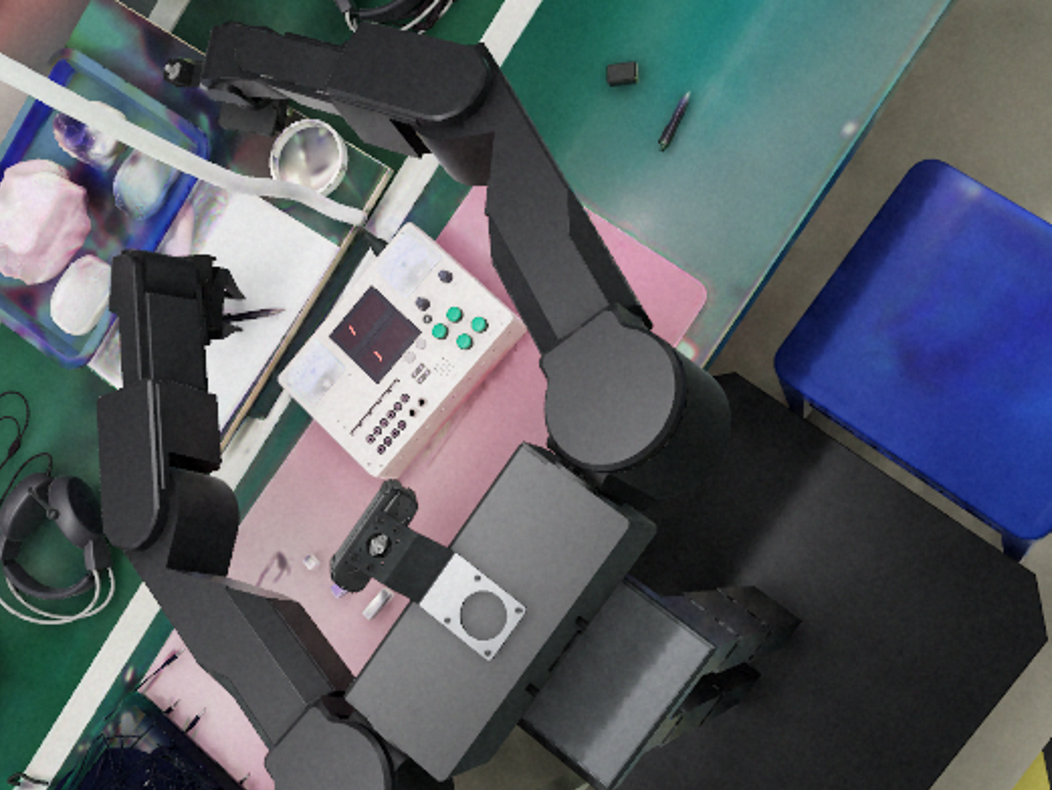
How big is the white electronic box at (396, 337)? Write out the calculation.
Real span ≈ 24.6 cm
Opposite edges: (321, 425), (461, 264)
Span in pixels = √((461 − 321)² + (425 − 264)²) = 213 px
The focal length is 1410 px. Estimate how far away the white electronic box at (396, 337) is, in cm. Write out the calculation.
Distance = focal length × real span ÷ span in pixels = 1410 × 24.6 ÷ 213 = 162.8 cm
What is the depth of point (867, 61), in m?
1.521
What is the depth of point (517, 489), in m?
1.125
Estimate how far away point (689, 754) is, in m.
2.005
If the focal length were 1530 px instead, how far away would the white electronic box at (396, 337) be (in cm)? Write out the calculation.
Distance = focal length × real span ÷ span in pixels = 1530 × 24.6 ÷ 213 = 176.7 cm
